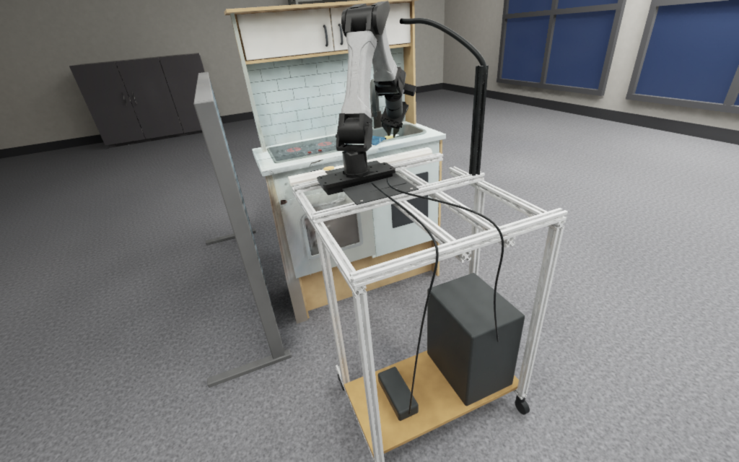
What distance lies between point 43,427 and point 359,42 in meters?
1.470

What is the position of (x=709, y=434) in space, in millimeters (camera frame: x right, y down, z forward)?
(891, 533, 928)

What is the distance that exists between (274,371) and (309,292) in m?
0.326

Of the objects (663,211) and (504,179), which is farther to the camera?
(504,179)

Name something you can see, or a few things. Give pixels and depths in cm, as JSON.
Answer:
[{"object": "cupboard door", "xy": [296, 37], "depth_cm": 115.4}]

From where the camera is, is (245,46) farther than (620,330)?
No

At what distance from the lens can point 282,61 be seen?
1224mm

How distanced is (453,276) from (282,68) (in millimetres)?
1086

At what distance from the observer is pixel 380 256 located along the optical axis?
1.488 meters

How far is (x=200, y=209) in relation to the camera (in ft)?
8.032

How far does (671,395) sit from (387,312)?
906 mm

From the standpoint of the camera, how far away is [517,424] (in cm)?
99.1

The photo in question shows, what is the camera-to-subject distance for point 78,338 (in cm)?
143.2

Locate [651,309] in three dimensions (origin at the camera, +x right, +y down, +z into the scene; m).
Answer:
(1.054, 0.293, 1.323)

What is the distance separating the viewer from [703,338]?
119.2 centimetres

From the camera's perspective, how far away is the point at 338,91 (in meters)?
1.341

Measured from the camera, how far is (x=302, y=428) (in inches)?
40.52

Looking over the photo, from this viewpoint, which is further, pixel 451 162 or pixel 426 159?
pixel 451 162
